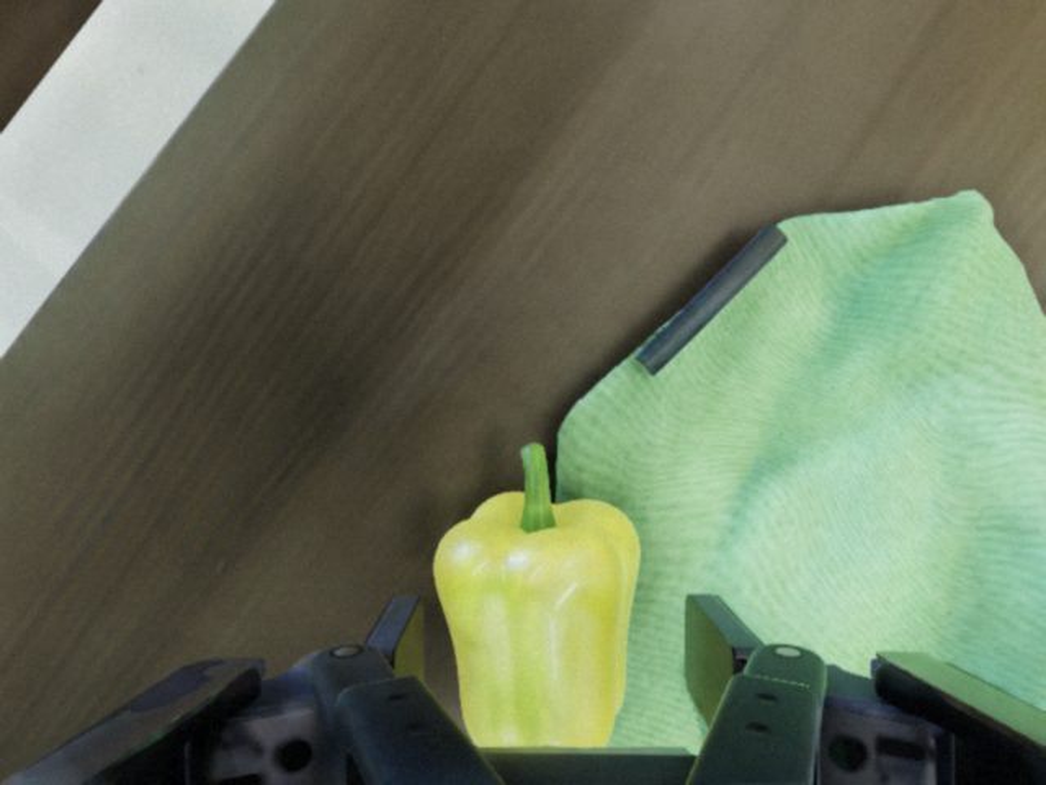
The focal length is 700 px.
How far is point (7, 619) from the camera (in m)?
0.189
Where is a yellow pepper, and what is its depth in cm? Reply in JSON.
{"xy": [523, 628], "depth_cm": 14.8}
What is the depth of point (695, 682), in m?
0.154
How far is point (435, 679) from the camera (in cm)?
19.3
